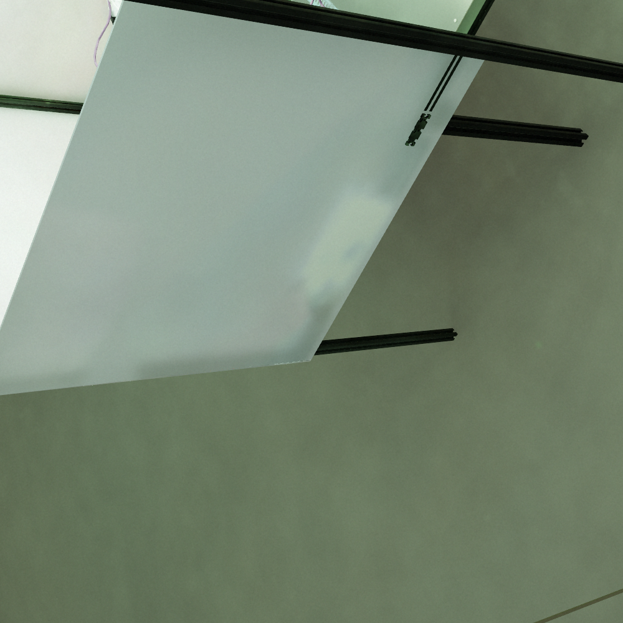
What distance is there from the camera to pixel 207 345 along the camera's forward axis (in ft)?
9.307

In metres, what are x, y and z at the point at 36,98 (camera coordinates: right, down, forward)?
(-0.895, -0.694, 3.593)

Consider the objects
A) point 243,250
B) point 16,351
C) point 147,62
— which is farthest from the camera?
point 243,250

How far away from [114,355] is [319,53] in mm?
874

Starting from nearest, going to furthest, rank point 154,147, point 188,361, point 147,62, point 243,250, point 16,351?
point 147,62
point 154,147
point 16,351
point 243,250
point 188,361

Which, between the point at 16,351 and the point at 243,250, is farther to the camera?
the point at 243,250

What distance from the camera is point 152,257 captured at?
248.4 centimetres

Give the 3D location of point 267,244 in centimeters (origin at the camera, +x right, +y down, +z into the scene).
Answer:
(-10.7, -16.3, 268.8)

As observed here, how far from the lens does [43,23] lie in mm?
3415

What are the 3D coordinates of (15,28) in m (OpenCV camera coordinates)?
(-0.904, -0.864, 3.375)

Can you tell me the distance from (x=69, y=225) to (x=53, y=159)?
1.209m

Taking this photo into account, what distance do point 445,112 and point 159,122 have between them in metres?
0.820

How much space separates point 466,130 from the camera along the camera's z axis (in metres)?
2.860

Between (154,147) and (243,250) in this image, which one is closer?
(154,147)

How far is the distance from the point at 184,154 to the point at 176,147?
32 mm

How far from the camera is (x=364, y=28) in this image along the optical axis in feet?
7.556

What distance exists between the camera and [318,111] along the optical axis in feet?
8.068

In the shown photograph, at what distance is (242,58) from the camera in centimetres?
222.3

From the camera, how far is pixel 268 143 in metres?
2.439

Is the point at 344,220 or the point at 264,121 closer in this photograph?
the point at 264,121

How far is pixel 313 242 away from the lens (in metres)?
2.786

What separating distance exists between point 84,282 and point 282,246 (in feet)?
1.760

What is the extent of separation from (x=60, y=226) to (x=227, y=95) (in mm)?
434
